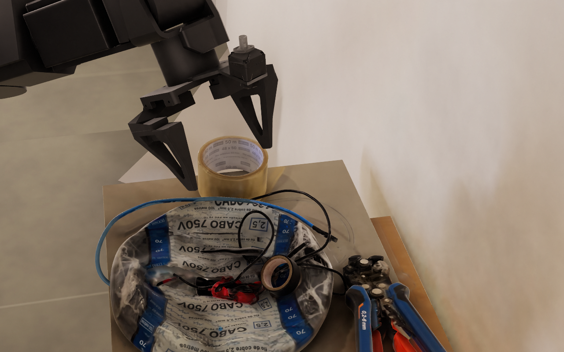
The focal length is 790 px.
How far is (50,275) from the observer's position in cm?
156.0

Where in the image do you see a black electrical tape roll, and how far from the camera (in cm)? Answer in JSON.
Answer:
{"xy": [265, 271], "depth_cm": 86.0}

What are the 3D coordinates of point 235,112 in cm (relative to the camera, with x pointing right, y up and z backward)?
(-11.8, 16.2, -201.5)

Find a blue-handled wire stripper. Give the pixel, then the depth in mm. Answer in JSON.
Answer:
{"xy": [392, 297], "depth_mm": 843}

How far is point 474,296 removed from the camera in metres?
0.783

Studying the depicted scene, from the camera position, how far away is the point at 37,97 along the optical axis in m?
2.041

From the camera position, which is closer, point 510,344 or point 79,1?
point 510,344

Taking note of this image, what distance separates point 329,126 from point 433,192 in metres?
0.439

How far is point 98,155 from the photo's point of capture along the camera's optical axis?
185.9 cm

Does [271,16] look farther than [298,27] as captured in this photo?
Yes

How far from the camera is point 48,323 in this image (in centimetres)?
146.6

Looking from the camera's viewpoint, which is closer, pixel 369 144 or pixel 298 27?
pixel 369 144

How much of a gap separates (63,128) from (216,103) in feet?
1.272

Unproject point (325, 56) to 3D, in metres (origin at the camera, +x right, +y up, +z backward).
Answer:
(0.070, 0.191, -1.260)

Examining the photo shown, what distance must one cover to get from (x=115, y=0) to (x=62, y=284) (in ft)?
2.944

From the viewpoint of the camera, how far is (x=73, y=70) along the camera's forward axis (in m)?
0.907

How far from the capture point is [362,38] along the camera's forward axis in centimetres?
105.8

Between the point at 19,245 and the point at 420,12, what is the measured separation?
1.083 metres

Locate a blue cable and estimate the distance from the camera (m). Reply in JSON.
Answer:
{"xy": [102, 239], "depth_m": 0.878}

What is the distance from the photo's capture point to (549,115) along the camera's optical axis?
0.606 metres
